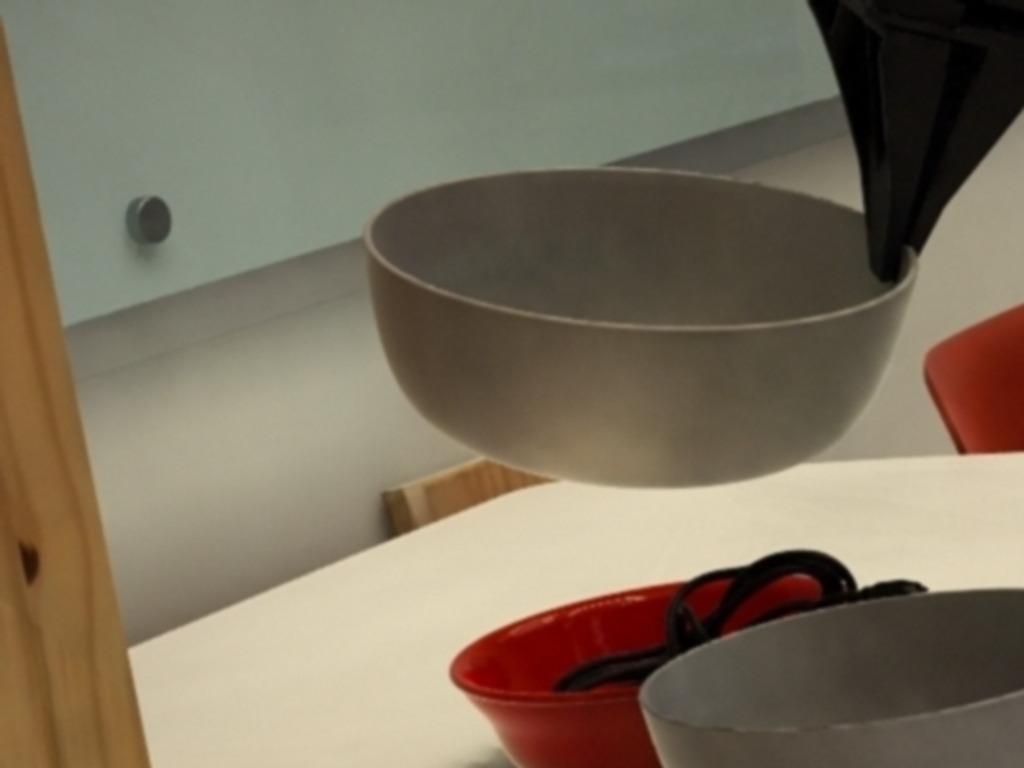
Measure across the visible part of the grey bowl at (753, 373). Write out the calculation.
Physical size ~ 15.7 cm
Opposite edges: (376, 327), (903, 327)
Apparent size = 903 - 376 = 527 px
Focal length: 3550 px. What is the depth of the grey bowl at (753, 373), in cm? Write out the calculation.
Depth = focal length * physical size / apparent size = 3550 * 15.7 / 527 = 105.8 cm
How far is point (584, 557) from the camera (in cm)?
177.4
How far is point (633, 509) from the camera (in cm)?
187.5
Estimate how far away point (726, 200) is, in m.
1.164
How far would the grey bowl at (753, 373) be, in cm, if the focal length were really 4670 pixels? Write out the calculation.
Depth = focal length * physical size / apparent size = 4670 * 15.7 / 527 = 139.1 cm
